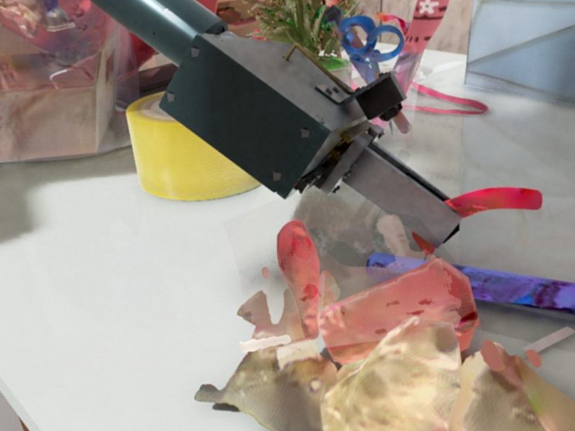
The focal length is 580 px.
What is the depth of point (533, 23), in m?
0.677
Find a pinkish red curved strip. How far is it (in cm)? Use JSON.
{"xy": [525, 198], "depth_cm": 33.9}
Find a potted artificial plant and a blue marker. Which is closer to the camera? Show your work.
Potted artificial plant: pixel (288, 28), depth ≈ 58.9 cm
Blue marker: pixel (487, 281), depth ≈ 31.8 cm
Compare the depths: 31.8 < 58.9
Closer: blue marker
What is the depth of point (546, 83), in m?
0.681
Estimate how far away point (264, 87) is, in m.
0.282
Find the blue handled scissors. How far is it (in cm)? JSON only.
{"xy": [365, 24], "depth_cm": 49.3}
